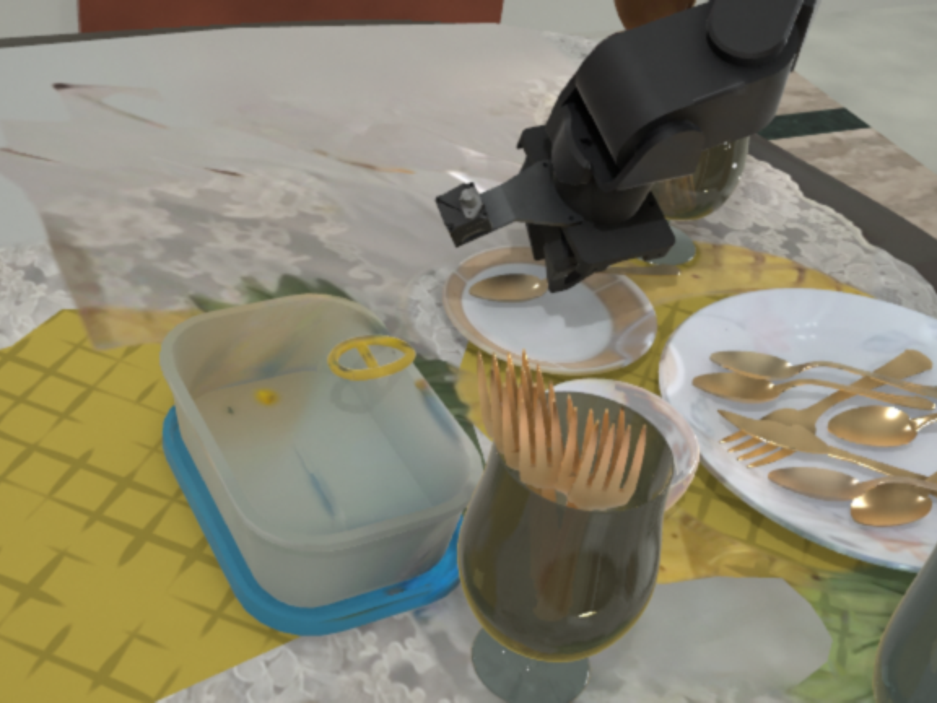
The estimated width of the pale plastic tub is 13.0 cm.
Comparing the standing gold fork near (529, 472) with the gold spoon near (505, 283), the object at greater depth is the gold spoon.
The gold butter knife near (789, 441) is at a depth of 76.5 cm.
